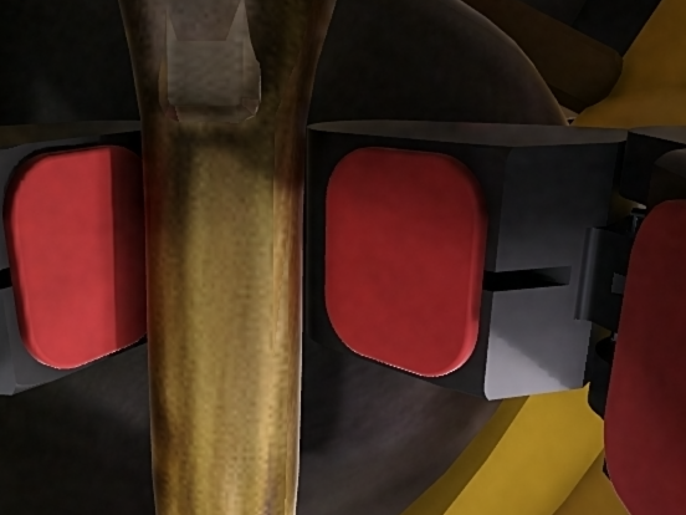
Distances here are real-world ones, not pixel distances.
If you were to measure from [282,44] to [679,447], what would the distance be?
7.5 centimetres

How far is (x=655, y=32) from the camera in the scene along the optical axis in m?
0.23

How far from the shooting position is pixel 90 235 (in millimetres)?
123

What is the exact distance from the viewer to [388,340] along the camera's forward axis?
12.6cm

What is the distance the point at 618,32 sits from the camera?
276 millimetres

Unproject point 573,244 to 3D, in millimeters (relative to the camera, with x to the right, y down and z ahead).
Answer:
(33, -1, 117)

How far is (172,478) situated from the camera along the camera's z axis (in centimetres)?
12.7

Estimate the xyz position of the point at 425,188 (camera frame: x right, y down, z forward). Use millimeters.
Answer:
(12, -9, 116)

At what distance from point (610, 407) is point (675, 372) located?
0.02 m

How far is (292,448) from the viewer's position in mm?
132

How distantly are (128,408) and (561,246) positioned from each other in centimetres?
12.5

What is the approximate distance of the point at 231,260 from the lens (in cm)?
11.9

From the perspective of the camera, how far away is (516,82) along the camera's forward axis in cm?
17.8

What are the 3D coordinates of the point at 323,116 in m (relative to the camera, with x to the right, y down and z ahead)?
(-0.005, -0.031, 0.181)

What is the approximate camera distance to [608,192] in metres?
0.12
